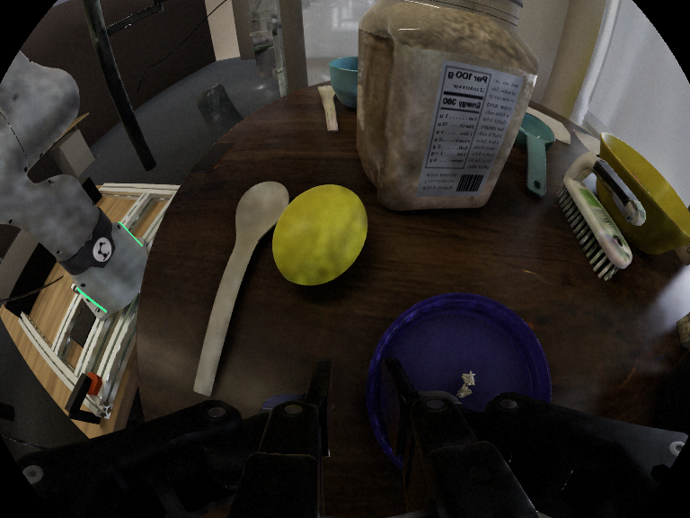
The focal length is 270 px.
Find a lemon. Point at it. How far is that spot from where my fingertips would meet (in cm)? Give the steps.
Where the fingertips would meet: pixel (356, 380), depth: about 10.1 cm
Lemon: pixel (322, 253), depth: about 11.7 cm
Forward = object depth - fingertip depth = 11.7 - 10.1 = 1.6 cm
Right of the fingertips: about -1.5 cm
Down from the fingertips: about -5.2 cm
Straight-line distance = sqrt(forward^2 + right^2 + down^2) = sqrt(1.6^2 + (-1.5)^2 + (-5.2)^2) = 5.6 cm
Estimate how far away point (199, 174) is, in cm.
21.6
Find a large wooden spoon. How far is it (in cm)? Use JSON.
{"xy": [261, 207], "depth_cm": 18.2}
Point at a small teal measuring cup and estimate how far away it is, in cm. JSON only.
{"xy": [530, 138], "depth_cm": 21.7}
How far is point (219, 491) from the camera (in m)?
0.044
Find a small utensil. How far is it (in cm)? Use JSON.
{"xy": [325, 91], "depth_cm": 30.2}
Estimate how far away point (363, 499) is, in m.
0.083
